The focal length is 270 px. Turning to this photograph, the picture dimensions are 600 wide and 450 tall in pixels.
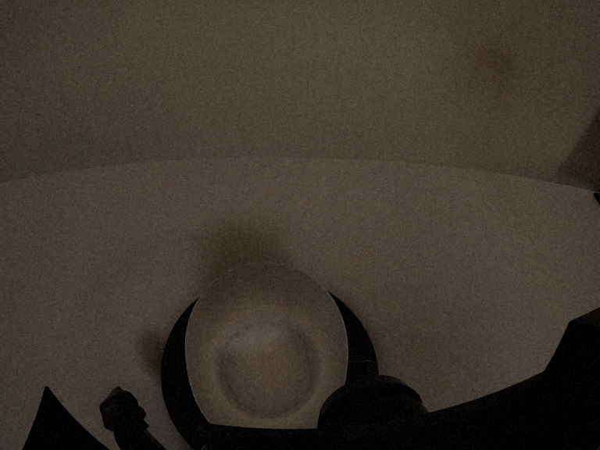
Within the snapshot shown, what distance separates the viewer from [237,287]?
105 millimetres

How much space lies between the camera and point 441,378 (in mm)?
132

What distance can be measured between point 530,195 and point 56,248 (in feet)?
1.67

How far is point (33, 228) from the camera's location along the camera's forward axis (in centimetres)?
16.2

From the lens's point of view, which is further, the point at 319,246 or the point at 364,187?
the point at 364,187

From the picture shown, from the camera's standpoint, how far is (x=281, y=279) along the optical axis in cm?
10.5

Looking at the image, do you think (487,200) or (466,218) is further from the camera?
(487,200)

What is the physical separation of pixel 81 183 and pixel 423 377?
32.2 cm

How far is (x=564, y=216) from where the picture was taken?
0.802ft

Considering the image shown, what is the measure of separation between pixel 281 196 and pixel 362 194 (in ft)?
0.22

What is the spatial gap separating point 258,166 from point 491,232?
0.734 ft

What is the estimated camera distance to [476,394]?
12.4cm

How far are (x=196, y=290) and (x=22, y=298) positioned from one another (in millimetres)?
158

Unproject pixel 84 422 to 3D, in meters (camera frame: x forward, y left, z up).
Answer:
(0.091, 0.127, -0.116)

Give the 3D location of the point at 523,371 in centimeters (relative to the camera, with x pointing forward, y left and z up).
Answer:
(13.1, -16.7, -10.9)

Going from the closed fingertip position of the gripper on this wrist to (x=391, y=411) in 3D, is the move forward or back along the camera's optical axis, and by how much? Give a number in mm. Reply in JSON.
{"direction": "back", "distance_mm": 86}

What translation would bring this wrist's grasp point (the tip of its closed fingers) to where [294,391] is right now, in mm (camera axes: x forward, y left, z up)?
(12, 5, -29)

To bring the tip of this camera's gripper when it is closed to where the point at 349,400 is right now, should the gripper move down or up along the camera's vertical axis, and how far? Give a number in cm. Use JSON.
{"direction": "up", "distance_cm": 3.5}

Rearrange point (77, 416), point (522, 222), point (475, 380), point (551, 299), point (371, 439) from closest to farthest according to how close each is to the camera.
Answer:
point (371, 439) → point (77, 416) → point (475, 380) → point (551, 299) → point (522, 222)

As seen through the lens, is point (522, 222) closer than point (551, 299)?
No

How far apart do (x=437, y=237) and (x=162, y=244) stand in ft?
0.69

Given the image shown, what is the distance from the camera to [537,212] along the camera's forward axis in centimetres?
23.9

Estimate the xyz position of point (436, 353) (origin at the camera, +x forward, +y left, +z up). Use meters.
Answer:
(0.142, -0.086, -0.081)

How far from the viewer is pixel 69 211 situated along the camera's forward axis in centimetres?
17.9

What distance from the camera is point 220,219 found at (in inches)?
7.46

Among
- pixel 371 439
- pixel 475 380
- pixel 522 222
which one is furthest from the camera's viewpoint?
pixel 522 222

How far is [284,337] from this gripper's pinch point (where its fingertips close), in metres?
0.03
